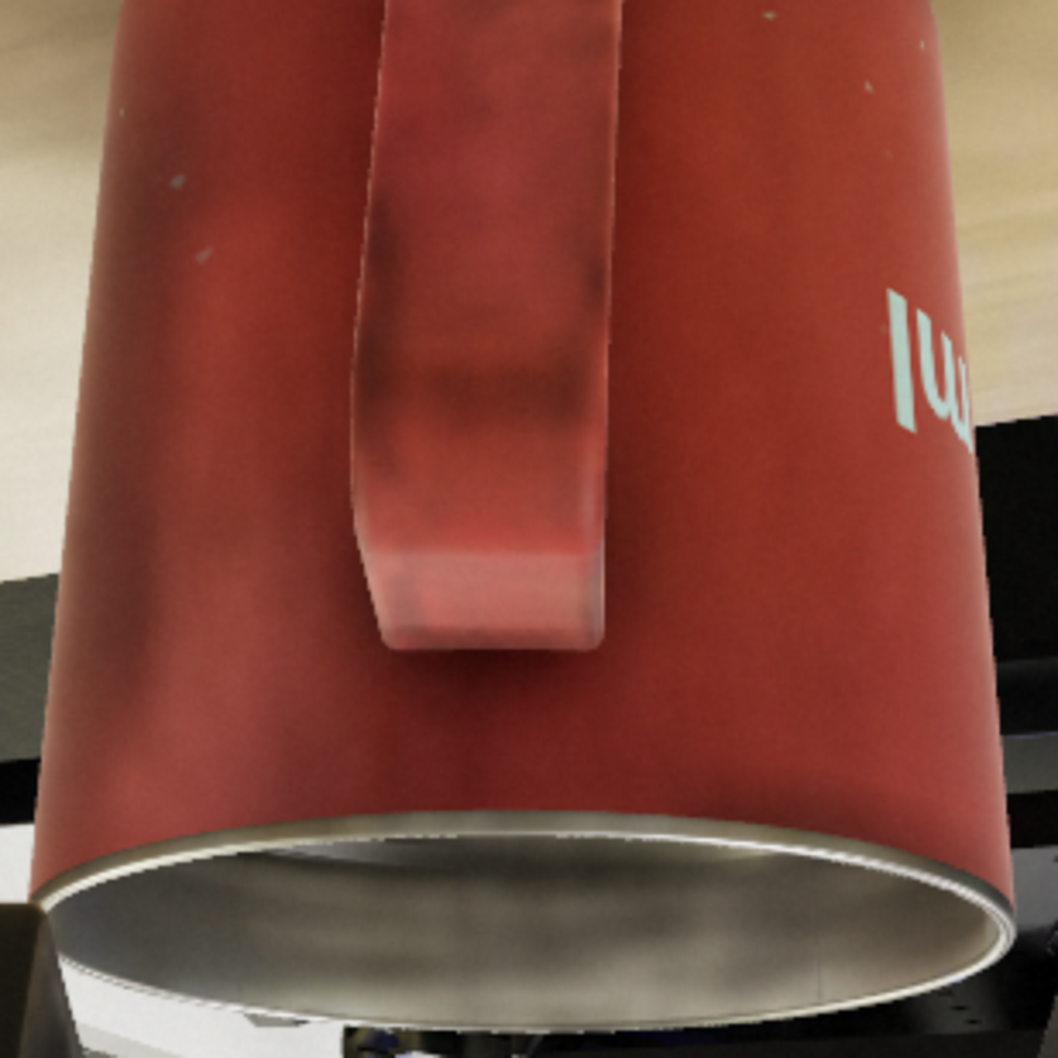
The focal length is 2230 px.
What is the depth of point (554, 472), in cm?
13.9
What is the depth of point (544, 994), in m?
0.231
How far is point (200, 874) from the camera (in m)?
0.221
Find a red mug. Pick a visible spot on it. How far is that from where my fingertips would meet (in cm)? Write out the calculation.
Where the fingertips would meet: pixel (564, 967), depth ≈ 11.1 cm
Red mug: pixel (568, 307), depth ≈ 14.0 cm
Forward = object depth − fingertip depth = 14.0 − 11.1 = 2.9 cm
Right of the fingertips ≈ 0.1 cm
Down from the fingertips ≈ -3.4 cm
Straight-line distance = √(forward² + right² + down²) = √(2.9² + 0.1² + (-3.4)²) = 4.5 cm
